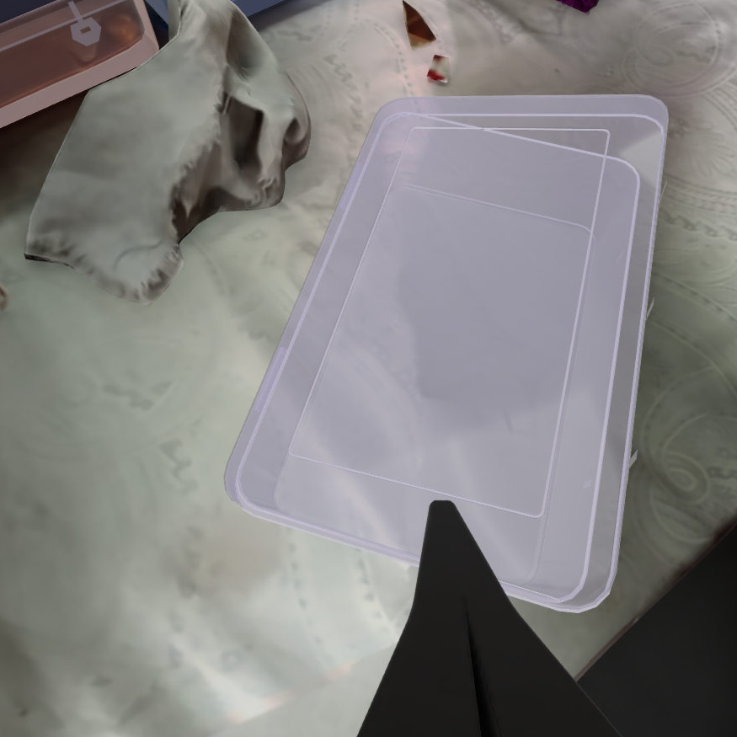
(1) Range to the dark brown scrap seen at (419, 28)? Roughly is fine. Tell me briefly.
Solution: Estimated at 11 inches.
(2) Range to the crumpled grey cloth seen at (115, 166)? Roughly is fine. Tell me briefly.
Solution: Estimated at 8 inches.
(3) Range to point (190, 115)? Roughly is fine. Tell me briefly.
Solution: Estimated at 8 inches.
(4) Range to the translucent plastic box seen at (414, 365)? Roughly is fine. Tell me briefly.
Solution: Estimated at 5 inches.
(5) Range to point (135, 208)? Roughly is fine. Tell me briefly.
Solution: Estimated at 8 inches.
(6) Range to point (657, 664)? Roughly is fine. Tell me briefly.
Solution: Estimated at 14 inches.
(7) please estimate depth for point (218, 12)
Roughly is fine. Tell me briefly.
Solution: 7 inches from the camera.
